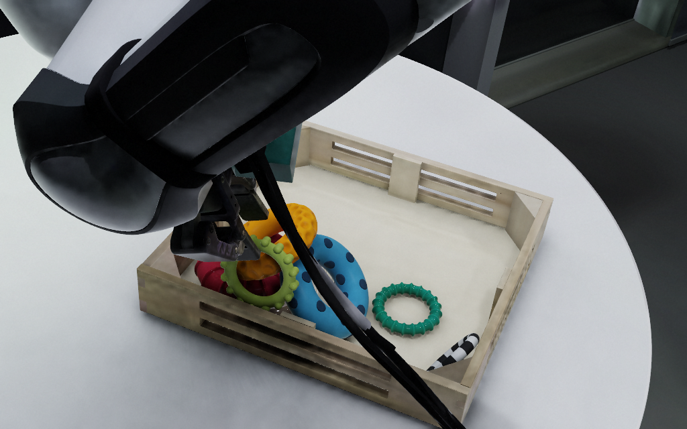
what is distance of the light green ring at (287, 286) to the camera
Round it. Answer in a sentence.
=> The light green ring at (287, 286) lies at roughly 78 centimetres from the camera.
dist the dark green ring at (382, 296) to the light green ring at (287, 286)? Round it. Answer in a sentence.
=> The segment joining the dark green ring at (382, 296) and the light green ring at (287, 286) has a length of 12 centimetres.
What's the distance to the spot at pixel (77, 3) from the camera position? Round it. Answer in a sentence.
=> Measured from the camera, the spot at pixel (77, 3) is 50 centimetres away.
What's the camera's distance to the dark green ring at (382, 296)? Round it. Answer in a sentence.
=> The dark green ring at (382, 296) appears at a camera distance of 87 centimetres.
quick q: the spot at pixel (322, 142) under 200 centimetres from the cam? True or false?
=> true
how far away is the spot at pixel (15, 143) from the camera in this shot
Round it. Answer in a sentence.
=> In this image, the depth of the spot at pixel (15, 143) is roughly 103 centimetres.
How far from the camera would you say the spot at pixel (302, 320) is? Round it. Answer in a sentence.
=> Seen from the camera, the spot at pixel (302, 320) lies at a depth of 78 centimetres.
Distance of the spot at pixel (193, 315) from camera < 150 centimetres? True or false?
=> true
